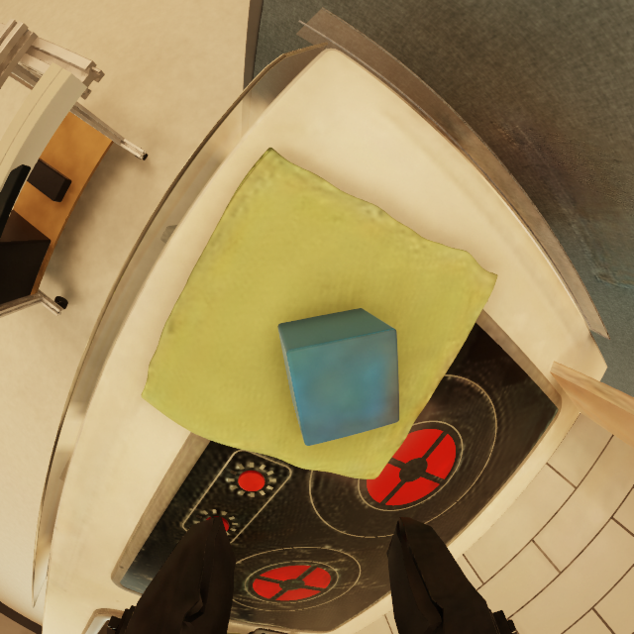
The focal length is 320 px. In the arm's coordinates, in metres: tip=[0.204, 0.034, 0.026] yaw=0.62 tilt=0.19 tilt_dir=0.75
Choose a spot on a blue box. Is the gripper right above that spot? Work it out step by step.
Blue box: at (353, 357)
Spot straight below the gripper: (293, 463)
Error right in the picture: about 0.013 m
Error up in the picture: about 0.057 m
Picture right, in the arm's axes = (cos(yaw), sin(yaw)) = (cos(0.62), sin(0.62)) = (0.814, 0.581)
Picture up, in the arm's axes = (-sin(yaw), cos(yaw)) = (-0.581, 0.814)
Move = error right * picture right + error up * picture up = 0.013 * (0.814, 0.581) + 0.057 * (-0.581, 0.814) = (-0.023, 0.054) m
Goal = tip + move = (0.204, 0.034) + (-0.023, 0.054) = (0.181, 0.088) m
Distance to move = sqrt((-0.023)^2 + 0.054^2) = 0.059 m
Lined up (within 0.02 m)? 0.059 >= 0.02, so no
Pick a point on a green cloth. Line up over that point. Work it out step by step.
Green cloth: at (347, 262)
Spot straight below the gripper: (293, 463)
Error right in the picture: about 0.020 m
Error up in the picture: about 0.079 m
Picture right, in the arm's axes = (cos(yaw), sin(yaw)) = (cos(0.62), sin(0.62)) = (0.814, 0.581)
Picture up, in the arm's axes = (-sin(yaw), cos(yaw)) = (-0.581, 0.814)
Move = error right * picture right + error up * picture up = 0.020 * (0.814, 0.581) + 0.079 * (-0.581, 0.814) = (-0.030, 0.076) m
Goal = tip + move = (0.204, 0.034) + (-0.030, 0.076) = (0.174, 0.110) m
Distance to move = sqrt((-0.030)^2 + 0.076^2) = 0.082 m
Lined up before the move (within 0.02 m)? 0.082 >= 0.02, so no
